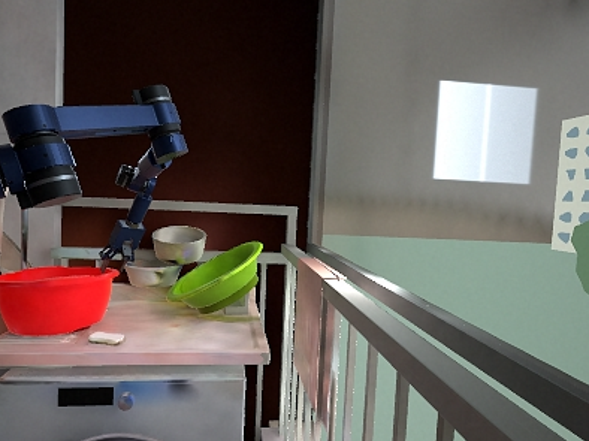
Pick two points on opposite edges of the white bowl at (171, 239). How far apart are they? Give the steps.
Physical size: about 18.2 cm
Edges: (153, 245), (204, 245)
Size in pixels = 204 - 153 = 51 px
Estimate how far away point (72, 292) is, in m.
1.21
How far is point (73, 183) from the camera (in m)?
0.79
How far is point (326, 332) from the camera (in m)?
1.16
